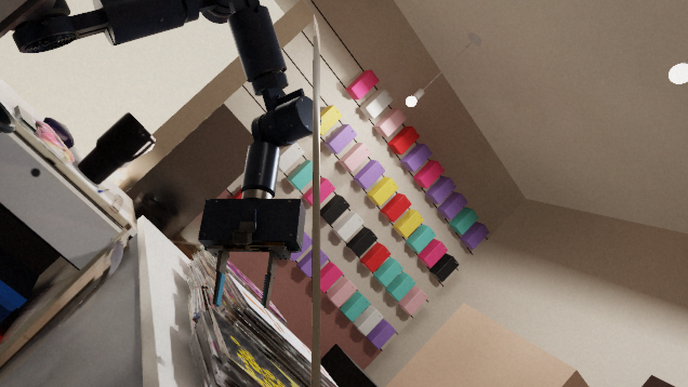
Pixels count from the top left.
How wide is the black tumbler from the gripper's point of view? Reply in plain English.
In reality, the black tumbler is 0.3 feet wide.

How long is the black tumbler, measured along its longest visible side? Reply in plain English.
The longest side of the black tumbler is approximately 0.7 feet.

distance from camera to the black tumbler? Reply in plain English.
The distance between the lens and the black tumbler is 4.6 feet.

